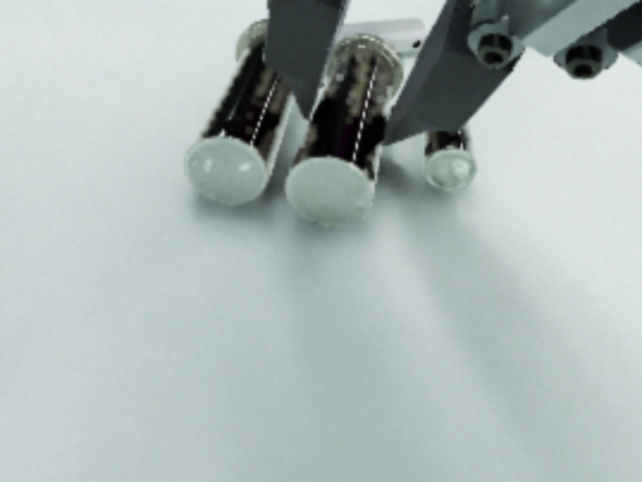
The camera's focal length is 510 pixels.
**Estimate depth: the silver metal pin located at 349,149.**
Depth: 11.1 cm.

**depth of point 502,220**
Roughly 12.4 cm from the viewpoint.

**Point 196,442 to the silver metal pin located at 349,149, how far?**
Looks like 5.9 cm.

